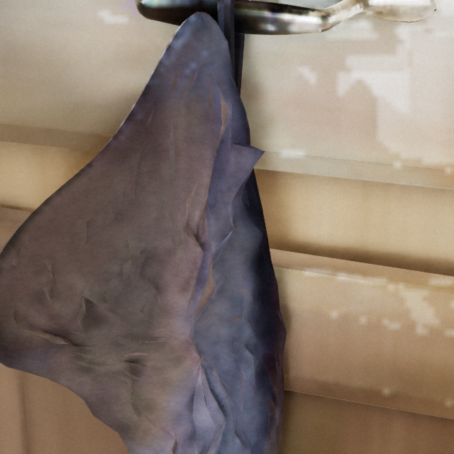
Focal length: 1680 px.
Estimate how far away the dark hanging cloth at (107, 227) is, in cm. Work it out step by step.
True span ≈ 8.6 cm
Edges: (18, 227), (266, 227)
Span in pixels = 266 − 18 = 248 px
Distance = focal length × true span ÷ span in pixels = 1680 × 8.6 ÷ 248 = 58.3 cm
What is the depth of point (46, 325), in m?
0.564
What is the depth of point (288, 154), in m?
0.601
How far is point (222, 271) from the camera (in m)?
0.580
